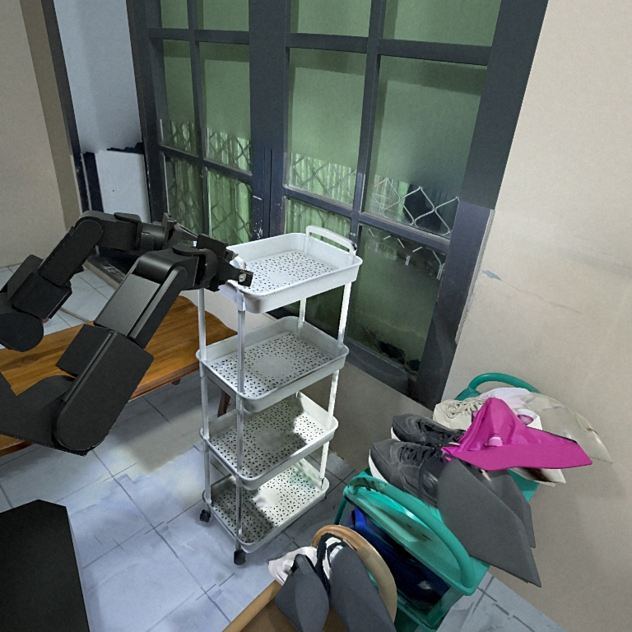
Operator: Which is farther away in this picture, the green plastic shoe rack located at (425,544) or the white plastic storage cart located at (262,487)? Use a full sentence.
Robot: Of the green plastic shoe rack located at (425,544) and the white plastic storage cart located at (262,487), the camera is farther from the white plastic storage cart.
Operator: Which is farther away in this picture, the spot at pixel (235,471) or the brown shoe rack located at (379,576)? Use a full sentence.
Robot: Of the spot at pixel (235,471) and the brown shoe rack located at (379,576), the camera is farther from the spot at pixel (235,471).
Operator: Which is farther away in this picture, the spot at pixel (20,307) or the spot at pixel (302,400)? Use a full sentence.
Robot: Of the spot at pixel (20,307) and the spot at pixel (302,400), the camera is farther from the spot at pixel (302,400).
